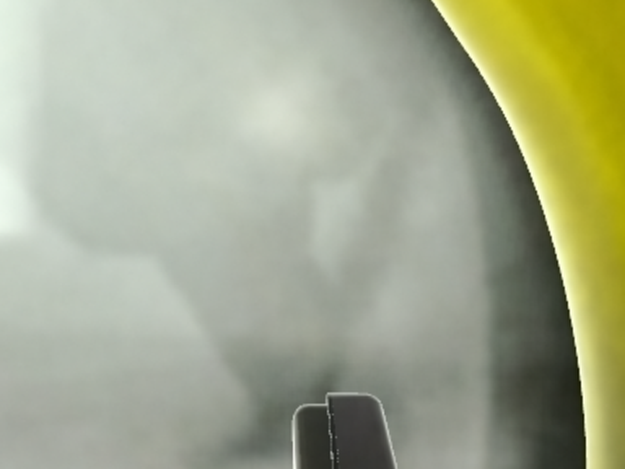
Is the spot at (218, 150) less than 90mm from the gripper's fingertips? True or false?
true
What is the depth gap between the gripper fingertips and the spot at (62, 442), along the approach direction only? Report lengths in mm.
about 11mm
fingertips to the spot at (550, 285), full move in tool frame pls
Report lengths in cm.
3.0cm right / 2.0cm up / 1.1cm forward
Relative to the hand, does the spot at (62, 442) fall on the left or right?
left
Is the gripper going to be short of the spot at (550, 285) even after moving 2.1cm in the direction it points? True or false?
false
